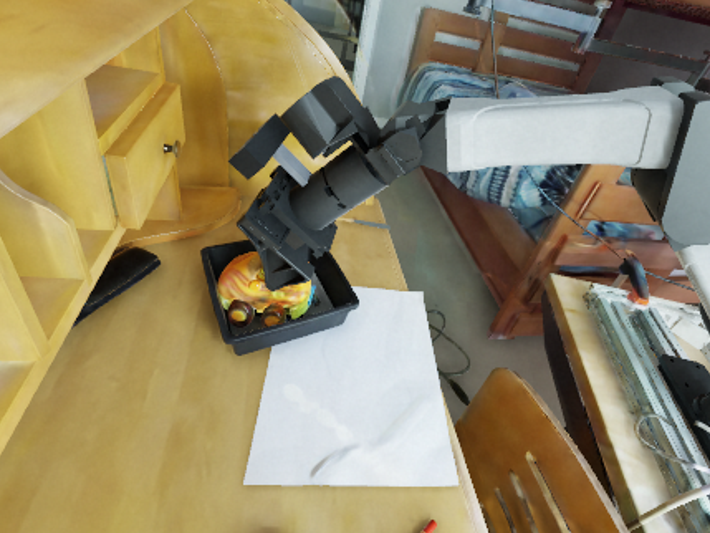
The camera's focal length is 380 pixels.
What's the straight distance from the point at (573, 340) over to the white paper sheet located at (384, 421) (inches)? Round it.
The Euclidean distance from the point at (573, 340) to the white paper sheet located at (384, 421) measures 14 inches.
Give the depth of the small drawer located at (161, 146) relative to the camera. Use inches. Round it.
Measured from the camera, the small drawer located at (161, 146) is 18 inches away.
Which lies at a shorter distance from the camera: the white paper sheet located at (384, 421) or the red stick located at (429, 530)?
When the white paper sheet located at (384, 421) and the red stick located at (429, 530) are compared by distance to the camera, the closer is the red stick.
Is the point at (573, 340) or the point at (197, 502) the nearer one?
Between the point at (573, 340) and the point at (197, 502), the one closer to the camera is the point at (197, 502).
